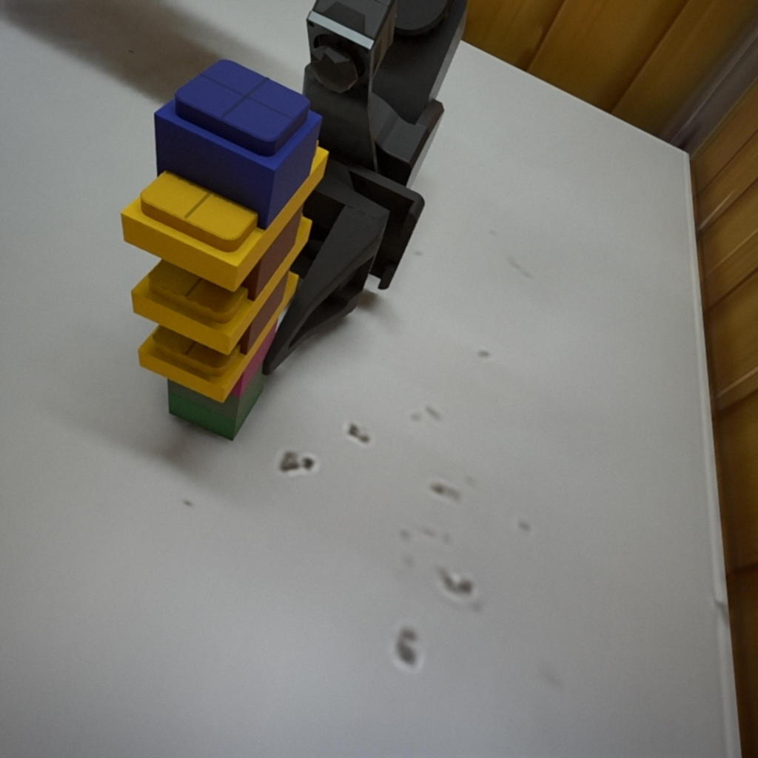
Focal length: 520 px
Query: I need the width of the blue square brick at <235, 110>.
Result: about 4.2cm
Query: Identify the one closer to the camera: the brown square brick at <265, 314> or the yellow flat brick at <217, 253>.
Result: the yellow flat brick
